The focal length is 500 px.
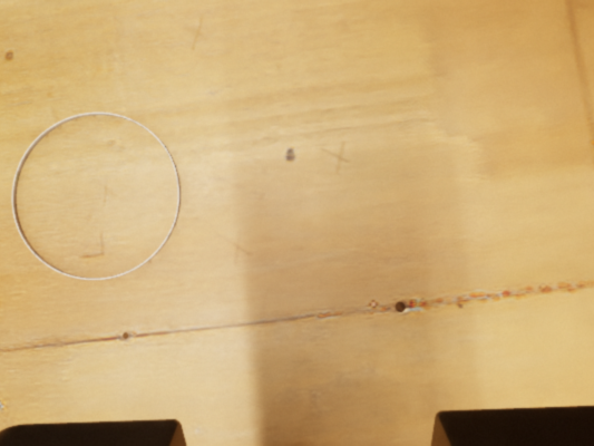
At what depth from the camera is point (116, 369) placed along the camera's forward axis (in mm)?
229

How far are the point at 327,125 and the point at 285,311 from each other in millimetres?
90

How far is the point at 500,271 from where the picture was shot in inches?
9.07

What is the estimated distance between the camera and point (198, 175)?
234mm

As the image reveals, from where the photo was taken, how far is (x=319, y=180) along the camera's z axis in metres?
0.234

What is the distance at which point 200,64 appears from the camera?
0.238 metres

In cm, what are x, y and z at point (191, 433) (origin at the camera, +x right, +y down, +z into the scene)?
(-4.8, 9.6, 22.7)

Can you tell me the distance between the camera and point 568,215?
0.760ft

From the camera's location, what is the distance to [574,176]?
0.233 m

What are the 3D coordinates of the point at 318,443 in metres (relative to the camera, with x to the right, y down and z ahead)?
(0.010, 0.100, 0.226)

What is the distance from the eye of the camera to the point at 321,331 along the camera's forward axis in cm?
22.9

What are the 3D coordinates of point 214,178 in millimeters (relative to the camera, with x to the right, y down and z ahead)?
(-39, -21, 234)

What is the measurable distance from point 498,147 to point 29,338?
237 millimetres

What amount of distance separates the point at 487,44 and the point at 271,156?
117mm

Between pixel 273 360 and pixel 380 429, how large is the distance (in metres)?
0.058

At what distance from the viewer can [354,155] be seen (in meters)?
0.234

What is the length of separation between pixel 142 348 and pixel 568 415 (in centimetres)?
21.0

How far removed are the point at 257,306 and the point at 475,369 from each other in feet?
0.341
